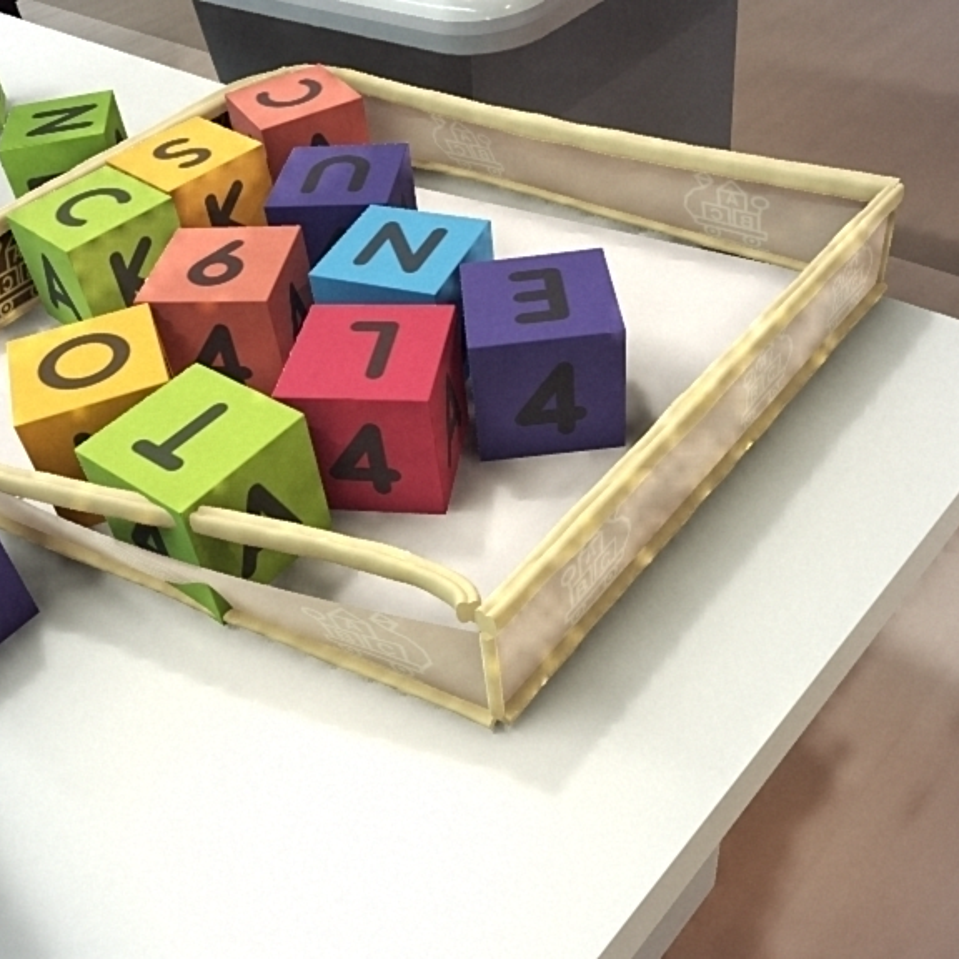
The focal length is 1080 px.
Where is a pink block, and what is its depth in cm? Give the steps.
Pixel: (383, 378)
Edges: (370, 305), (370, 511)
Span in the image = 511 - 305 = 206 px
True span ≈ 6.8 cm
Depth = focal length · true span / span in the image = 1080 · 6.8 / 206 = 35.7 cm
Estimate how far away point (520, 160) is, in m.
0.482
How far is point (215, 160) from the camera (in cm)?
45.0
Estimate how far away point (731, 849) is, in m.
1.035
